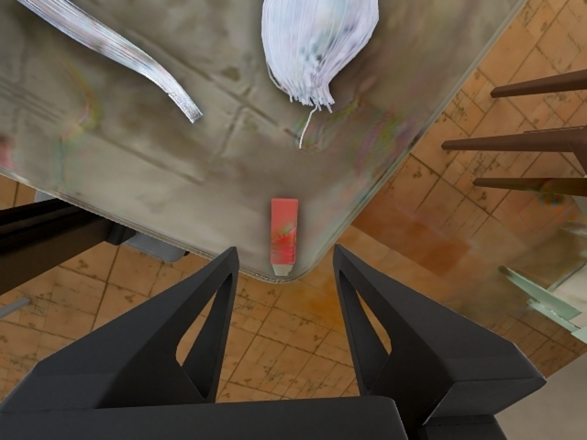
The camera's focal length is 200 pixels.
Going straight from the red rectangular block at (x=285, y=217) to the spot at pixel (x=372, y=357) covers 12.7 cm.
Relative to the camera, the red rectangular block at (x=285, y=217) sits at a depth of 18.7 cm.
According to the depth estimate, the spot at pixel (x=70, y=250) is 46.5 cm from the camera.
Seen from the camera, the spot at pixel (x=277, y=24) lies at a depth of 13.2 cm.
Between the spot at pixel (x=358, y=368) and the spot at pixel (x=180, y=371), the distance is 6.8 cm.
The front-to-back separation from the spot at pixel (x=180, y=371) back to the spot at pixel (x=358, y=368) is 2.6 cm.
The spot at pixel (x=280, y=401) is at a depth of 3.3 cm.
